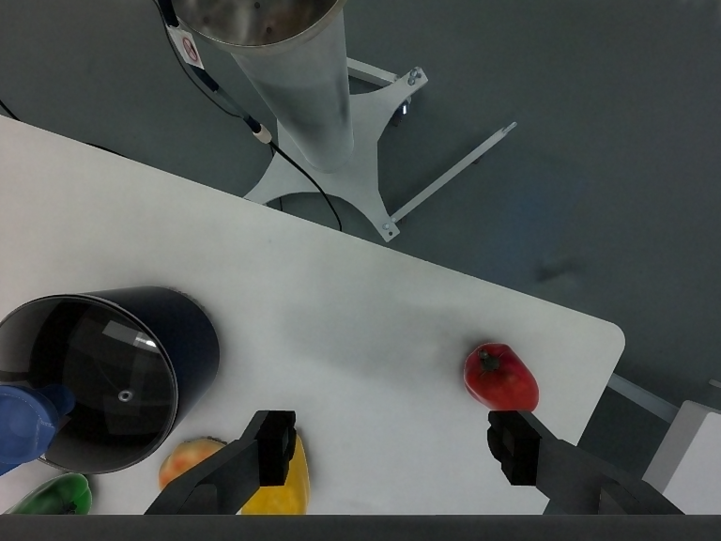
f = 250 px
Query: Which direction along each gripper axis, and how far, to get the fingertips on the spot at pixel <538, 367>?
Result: Right by 209 mm, down by 82 mm, forward by 204 mm
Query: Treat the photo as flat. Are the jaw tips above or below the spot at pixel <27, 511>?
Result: Above
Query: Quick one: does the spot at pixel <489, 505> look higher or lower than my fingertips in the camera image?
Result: Lower
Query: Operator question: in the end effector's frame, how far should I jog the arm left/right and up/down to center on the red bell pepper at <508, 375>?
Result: Right by 136 mm, down by 60 mm
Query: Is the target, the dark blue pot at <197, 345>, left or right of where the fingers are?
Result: Left
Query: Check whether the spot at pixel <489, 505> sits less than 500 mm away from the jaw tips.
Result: Yes
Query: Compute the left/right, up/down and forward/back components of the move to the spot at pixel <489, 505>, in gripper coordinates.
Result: Right by 161 mm, down by 279 mm, forward by 206 mm
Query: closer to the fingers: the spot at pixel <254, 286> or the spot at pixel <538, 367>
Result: The spot at pixel <254, 286>
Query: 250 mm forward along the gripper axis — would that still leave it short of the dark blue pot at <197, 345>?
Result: No
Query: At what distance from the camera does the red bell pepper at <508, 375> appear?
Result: 256 mm
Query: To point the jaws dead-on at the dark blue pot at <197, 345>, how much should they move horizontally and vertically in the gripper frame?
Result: Left by 183 mm, down by 33 mm
